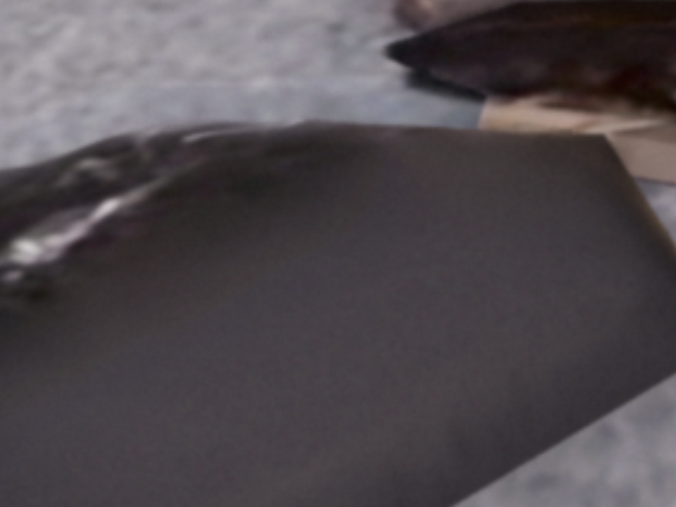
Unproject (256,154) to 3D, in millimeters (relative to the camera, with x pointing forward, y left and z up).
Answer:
(765, 23, 28)

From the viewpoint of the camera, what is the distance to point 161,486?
0.709m

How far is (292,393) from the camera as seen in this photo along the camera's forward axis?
0.723 metres

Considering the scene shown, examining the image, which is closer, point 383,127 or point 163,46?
point 383,127

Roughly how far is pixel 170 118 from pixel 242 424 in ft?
0.487

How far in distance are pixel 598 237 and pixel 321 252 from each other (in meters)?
0.078

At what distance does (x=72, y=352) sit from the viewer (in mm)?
723

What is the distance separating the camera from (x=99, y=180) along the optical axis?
2.488 ft

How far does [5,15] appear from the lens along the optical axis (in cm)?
85.2

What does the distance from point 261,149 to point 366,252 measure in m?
0.048

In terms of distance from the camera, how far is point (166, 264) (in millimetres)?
738

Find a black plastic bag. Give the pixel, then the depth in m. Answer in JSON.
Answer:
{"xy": [170, 314], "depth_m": 0.730}

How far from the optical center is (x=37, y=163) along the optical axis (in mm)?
778

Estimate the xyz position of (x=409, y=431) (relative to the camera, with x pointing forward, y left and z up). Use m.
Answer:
(0.728, -0.019, -0.048)

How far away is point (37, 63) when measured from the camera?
33.20 inches

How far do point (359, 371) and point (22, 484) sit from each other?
0.095 meters

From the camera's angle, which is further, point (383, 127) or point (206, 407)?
point (383, 127)
